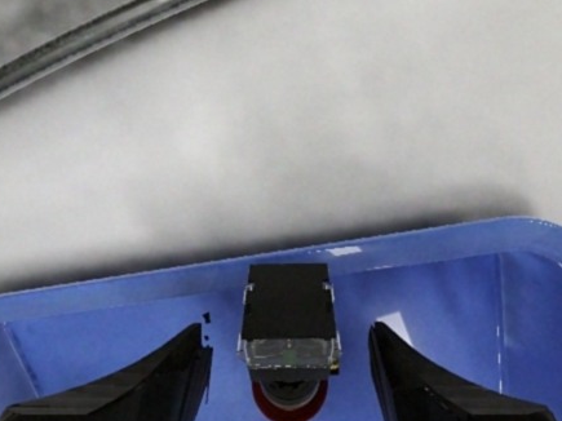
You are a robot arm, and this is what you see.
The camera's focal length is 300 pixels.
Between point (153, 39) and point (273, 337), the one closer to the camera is point (273, 337).
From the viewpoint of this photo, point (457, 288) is 5.9 inches away.
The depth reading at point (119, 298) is 5.4 inches.
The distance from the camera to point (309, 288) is 4.3 inches.
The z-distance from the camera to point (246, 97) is 5.3 inches.
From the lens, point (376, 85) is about 5.0 inches away.
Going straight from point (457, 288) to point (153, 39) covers 7.4 inches.
